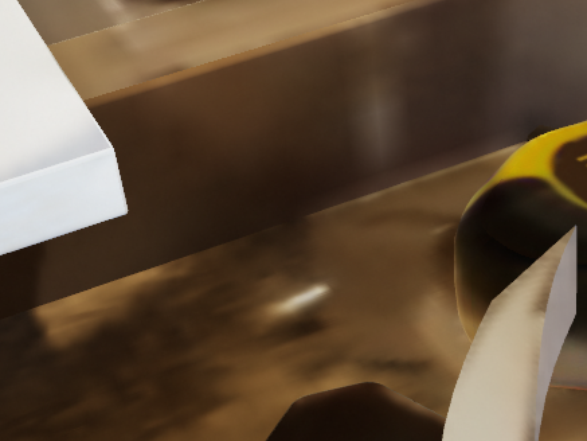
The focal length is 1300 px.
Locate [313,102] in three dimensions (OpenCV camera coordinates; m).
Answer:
(0.006, -0.035, 0.392)

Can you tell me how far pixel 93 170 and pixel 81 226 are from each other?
1.5 centimetres

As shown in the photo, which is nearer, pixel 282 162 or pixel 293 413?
pixel 293 413

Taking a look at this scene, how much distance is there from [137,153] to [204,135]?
2.1cm

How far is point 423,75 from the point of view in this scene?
0.40 metres

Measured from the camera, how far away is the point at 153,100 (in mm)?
370

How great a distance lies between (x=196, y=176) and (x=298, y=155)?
0.109 feet

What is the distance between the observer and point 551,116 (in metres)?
0.43

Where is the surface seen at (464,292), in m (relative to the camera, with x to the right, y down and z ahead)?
(0.044, 0.019, 0.337)

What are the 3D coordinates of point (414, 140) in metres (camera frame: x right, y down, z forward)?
(0.038, -0.025, 0.414)

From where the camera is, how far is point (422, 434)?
309 millimetres

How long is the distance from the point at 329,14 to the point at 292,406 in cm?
12.8

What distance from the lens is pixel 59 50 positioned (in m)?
0.39

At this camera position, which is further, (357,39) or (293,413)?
(357,39)

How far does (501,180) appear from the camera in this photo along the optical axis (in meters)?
0.35

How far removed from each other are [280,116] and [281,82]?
0.01 m

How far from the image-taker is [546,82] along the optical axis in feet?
1.39

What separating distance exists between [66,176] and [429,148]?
0.15m

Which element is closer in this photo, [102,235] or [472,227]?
[472,227]

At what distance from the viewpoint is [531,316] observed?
0.23m

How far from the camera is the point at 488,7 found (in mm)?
401
